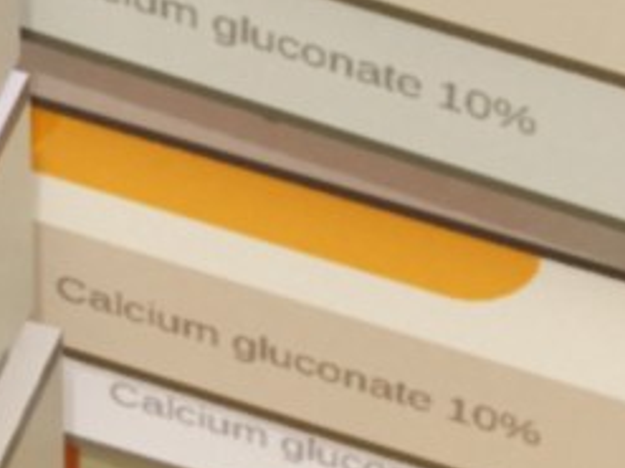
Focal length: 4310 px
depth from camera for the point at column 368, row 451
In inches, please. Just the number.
14.6
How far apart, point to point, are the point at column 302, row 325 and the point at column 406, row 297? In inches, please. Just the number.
0.4
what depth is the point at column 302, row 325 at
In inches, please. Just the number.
14.3
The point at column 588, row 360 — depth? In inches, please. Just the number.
14.1
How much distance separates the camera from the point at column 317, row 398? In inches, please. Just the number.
14.5
